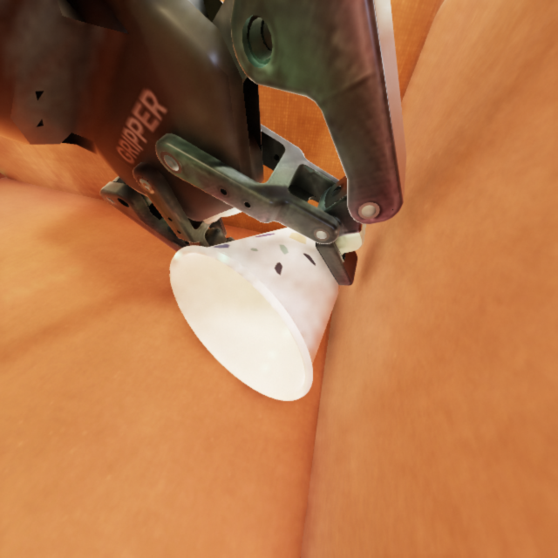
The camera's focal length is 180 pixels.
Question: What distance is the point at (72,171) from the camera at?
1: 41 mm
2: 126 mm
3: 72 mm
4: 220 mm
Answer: 4

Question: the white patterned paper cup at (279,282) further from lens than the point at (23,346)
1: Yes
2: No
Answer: 2

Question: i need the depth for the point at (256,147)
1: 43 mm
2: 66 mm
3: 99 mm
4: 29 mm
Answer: 2

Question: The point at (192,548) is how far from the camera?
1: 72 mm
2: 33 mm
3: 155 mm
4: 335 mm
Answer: 1

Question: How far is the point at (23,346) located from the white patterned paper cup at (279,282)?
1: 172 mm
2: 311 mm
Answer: 1

